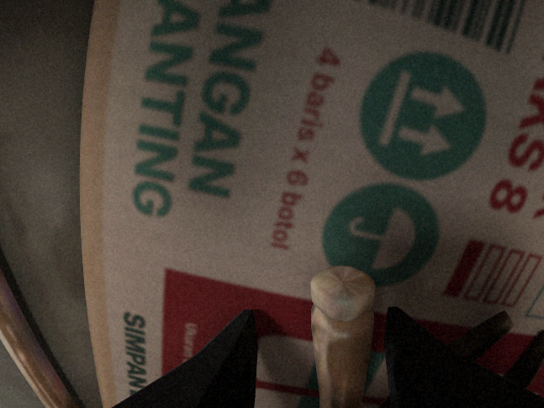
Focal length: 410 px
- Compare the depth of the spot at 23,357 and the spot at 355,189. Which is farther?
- The spot at 23,357 is deeper.
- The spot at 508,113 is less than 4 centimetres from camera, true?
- no
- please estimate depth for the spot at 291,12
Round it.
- Roughly 8 centimetres from the viewpoint.
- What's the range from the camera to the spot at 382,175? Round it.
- Estimated at 10 centimetres.
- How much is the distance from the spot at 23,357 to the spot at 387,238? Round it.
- About 15 centimetres, straight-line.
